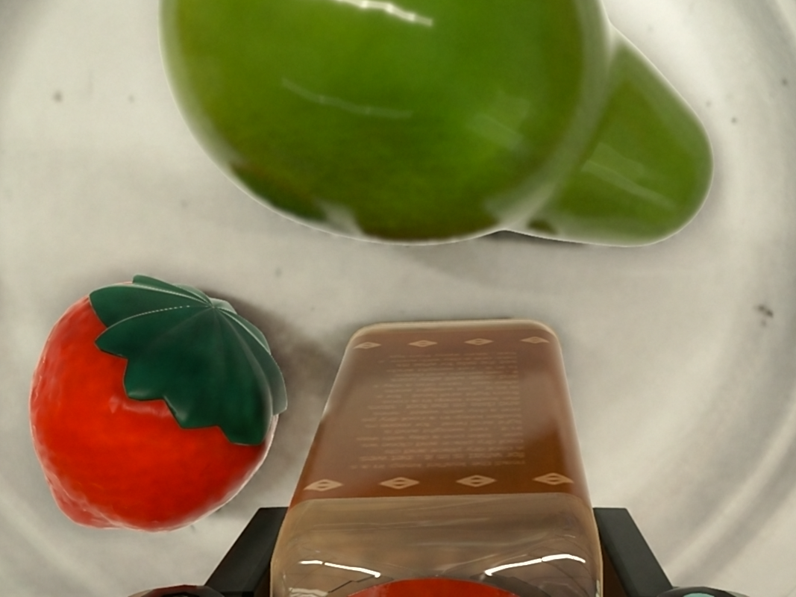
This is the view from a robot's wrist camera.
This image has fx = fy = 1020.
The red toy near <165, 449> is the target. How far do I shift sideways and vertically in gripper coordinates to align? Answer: Left: 4.6 cm and up: 1.6 cm.
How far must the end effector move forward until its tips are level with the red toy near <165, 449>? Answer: 0.7 cm.
